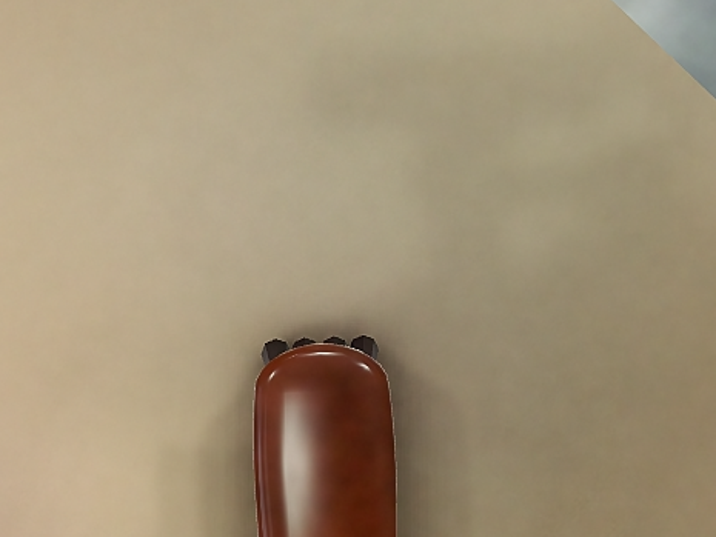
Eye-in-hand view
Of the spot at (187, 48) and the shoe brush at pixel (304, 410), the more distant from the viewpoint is the spot at (187, 48).
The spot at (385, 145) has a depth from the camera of 22.2cm.
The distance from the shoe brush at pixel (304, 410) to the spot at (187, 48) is 10.5cm.
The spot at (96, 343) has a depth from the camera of 21.6cm.
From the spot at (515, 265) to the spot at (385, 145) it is 4.9cm.
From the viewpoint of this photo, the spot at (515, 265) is 22.3cm away.
